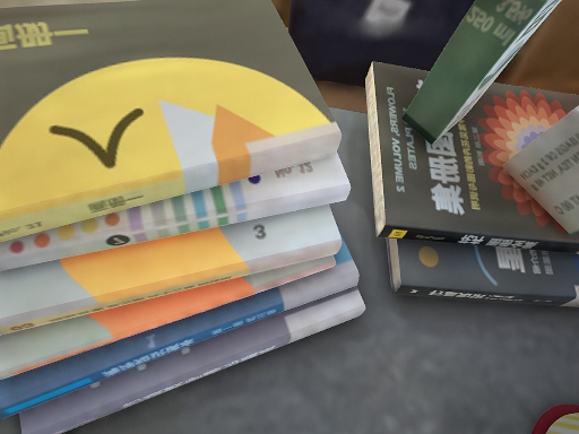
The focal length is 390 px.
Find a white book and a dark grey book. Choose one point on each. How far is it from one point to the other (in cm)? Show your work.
White book: at (287, 190), depth ~ 24.5 cm
Dark grey book: at (485, 283), depth ~ 31.2 cm
Difference in the image plane ~ 17.3 cm
Depth difference = 31.2 - 24.5 = 6.7 cm
Total distance = sqrt(difference in the image plane**2 + depth difference**2) = sqrt(17.3**2 + 6.7**2) = 18.6 cm
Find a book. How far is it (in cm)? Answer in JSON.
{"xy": [24, 345], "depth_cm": 21.6}
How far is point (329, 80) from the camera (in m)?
0.829
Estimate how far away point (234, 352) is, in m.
0.263
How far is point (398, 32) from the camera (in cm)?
72.4
